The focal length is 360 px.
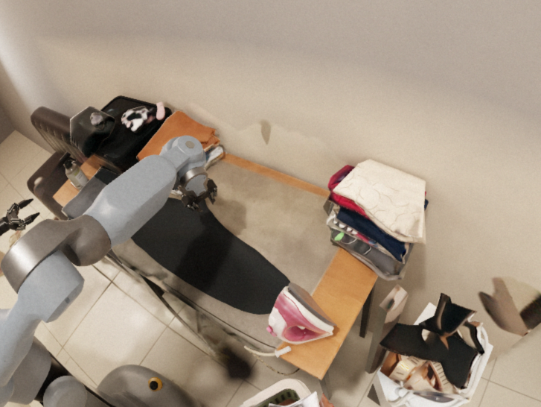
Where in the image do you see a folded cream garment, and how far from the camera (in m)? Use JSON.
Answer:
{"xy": [403, 191], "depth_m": 0.731}

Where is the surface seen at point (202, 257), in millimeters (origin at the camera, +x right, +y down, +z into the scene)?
(-180, 140, 931)

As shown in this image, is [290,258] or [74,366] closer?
[290,258]

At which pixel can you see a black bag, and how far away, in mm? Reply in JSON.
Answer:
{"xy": [92, 140], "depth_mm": 1076}

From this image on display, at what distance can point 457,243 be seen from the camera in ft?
2.701

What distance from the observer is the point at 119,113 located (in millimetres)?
1226

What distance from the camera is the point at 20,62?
187.0 cm

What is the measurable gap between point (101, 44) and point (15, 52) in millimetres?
1313

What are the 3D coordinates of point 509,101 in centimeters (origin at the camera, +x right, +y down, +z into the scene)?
(39.7, -18.1, 49.6)

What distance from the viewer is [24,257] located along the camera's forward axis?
389 millimetres

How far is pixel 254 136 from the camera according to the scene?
3.351ft

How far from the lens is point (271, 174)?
3.530 feet

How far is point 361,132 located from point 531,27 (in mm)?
435

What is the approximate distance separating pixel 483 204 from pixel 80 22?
1432mm

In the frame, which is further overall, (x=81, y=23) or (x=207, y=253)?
(x=81, y=23)

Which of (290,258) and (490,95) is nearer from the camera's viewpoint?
(490,95)

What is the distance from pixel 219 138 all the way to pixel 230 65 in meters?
0.313

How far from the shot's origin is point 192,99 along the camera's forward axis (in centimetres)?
106.5

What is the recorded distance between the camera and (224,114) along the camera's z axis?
1026 mm
